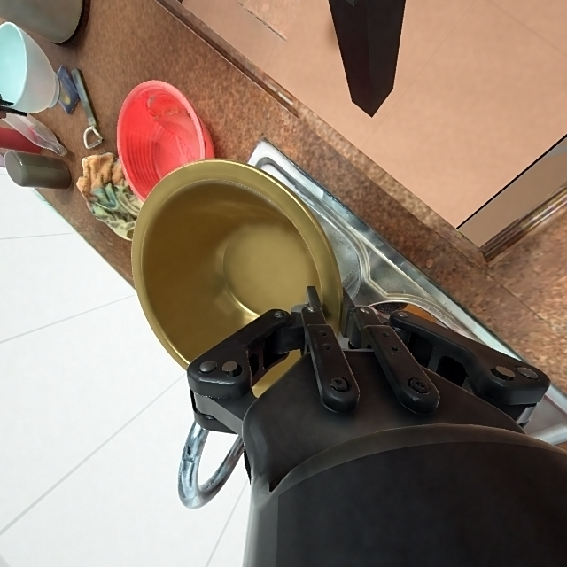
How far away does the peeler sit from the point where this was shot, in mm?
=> 550mm
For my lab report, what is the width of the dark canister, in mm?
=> 90mm
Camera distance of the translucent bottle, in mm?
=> 610mm
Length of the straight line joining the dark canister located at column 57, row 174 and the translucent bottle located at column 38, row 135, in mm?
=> 97mm
